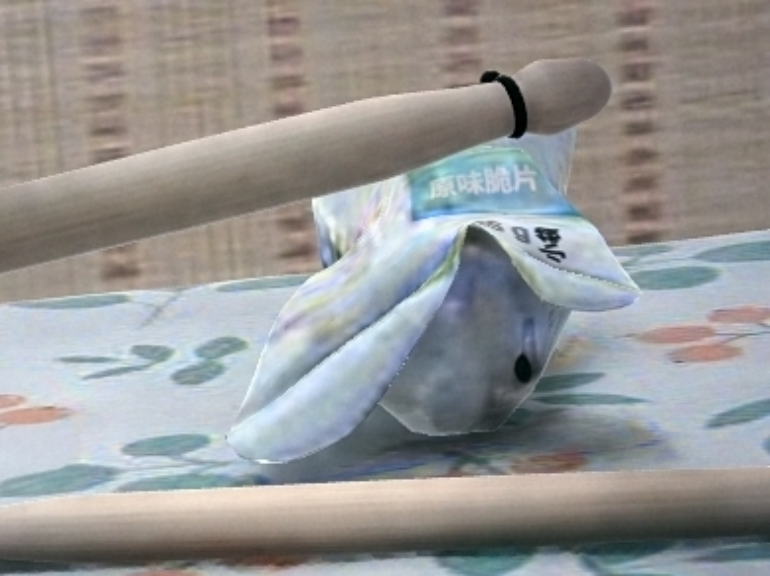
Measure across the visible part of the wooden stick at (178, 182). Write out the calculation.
Real size ≈ 1.5 cm
Edges: (170, 146), (190, 228)
Size in the image = sqrt((190 - 170)^2 + (228 - 146)^2) = 84 px
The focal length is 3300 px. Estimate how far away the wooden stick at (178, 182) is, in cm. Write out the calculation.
Depth = focal length * real size / size in the image = 3300 * 1.5 / 84 = 58.9 cm
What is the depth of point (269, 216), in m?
1.22
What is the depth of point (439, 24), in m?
1.22
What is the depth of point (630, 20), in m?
1.24
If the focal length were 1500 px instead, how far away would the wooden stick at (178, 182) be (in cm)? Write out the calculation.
Depth = focal length * real size / size in the image = 1500 * 1.5 / 84 = 26.8 cm
